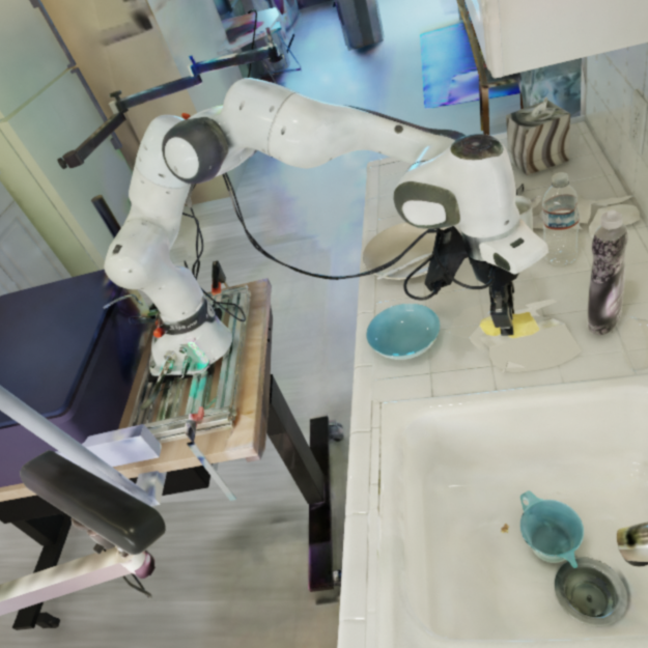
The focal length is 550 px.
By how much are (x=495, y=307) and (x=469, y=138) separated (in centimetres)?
27.0

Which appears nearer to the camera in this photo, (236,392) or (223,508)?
(236,392)

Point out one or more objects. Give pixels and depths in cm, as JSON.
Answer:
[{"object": "blue cup", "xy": [543, 522], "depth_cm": 97.9}, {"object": "blue bowl", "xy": [394, 322], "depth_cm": 114.3}, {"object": "striped tissue box", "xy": [526, 145], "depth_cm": 136.2}, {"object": "cabinet", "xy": [489, 37], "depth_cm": 73.8}, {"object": "dark soap bottle", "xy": [612, 270], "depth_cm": 90.1}]

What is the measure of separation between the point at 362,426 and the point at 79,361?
0.669 metres

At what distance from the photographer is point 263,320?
4.893 ft

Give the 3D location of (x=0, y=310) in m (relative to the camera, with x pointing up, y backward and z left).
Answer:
(0.038, -1.507, 0.890)

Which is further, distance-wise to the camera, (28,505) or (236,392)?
(28,505)

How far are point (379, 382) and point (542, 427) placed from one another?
0.985ft

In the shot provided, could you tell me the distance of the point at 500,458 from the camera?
1057mm

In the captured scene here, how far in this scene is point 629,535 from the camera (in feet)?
1.896

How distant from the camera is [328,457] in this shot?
1.972 metres

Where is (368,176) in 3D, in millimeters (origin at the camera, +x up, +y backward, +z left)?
(442, -1646, -133)

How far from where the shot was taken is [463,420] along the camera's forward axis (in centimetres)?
99.3

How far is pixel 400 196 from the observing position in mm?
830

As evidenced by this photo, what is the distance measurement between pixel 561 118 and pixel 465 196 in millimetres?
739

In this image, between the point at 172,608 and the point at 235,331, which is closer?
the point at 235,331

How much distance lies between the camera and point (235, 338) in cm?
141.3

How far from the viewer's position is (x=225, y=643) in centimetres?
170.5
